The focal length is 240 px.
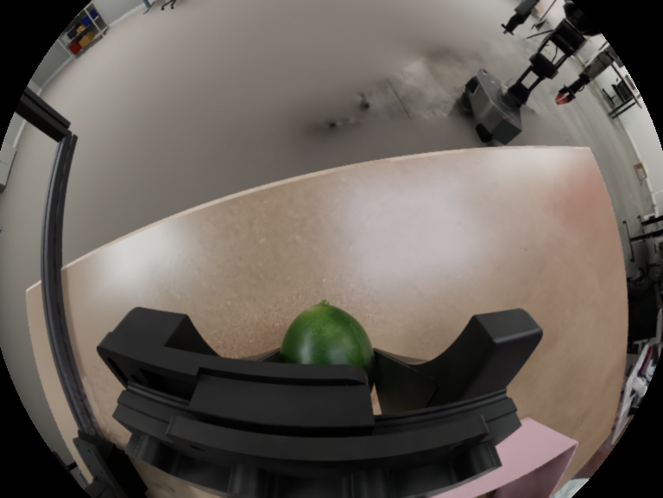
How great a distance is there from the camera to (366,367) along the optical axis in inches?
4.68

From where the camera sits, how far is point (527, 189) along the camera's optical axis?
0.921 feet

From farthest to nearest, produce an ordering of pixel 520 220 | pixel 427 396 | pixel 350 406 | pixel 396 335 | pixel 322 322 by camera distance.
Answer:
pixel 520 220 → pixel 396 335 → pixel 322 322 → pixel 427 396 → pixel 350 406

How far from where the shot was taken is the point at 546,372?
235mm

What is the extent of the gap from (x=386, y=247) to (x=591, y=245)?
18.44 inches

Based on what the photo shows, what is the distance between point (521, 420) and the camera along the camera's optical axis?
0.218 meters

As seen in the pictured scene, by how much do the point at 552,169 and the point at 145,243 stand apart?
2.222 ft

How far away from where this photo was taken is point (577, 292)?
257 mm

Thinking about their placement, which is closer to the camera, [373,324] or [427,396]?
[427,396]

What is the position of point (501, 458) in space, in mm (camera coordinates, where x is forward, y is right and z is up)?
(149, 201, -247)

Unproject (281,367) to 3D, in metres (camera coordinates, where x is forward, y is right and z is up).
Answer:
(0.036, -0.008, -0.019)

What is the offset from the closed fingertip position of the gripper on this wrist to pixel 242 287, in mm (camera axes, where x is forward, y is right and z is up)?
(97, -94, 28)

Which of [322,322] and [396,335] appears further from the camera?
[396,335]

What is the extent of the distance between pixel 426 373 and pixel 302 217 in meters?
0.216

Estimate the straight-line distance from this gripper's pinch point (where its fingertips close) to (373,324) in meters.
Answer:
0.108

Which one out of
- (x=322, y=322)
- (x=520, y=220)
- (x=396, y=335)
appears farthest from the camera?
(x=520, y=220)

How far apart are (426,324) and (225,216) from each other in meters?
0.261

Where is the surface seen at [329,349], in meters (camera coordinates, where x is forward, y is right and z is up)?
(0.115, -0.001, -0.052)

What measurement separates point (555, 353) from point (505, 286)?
184 millimetres

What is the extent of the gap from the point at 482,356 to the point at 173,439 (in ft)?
0.204

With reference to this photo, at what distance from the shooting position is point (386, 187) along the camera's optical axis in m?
0.269

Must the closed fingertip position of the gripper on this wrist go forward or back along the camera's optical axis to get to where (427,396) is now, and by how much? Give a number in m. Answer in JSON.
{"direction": "back", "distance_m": 0.085}

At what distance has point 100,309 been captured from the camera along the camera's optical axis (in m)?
0.230

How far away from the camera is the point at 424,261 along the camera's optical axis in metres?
0.257

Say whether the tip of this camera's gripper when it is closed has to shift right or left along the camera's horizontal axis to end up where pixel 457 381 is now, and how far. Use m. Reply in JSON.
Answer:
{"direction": "right", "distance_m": 0.038}

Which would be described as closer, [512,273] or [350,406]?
[350,406]

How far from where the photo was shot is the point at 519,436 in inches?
7.16
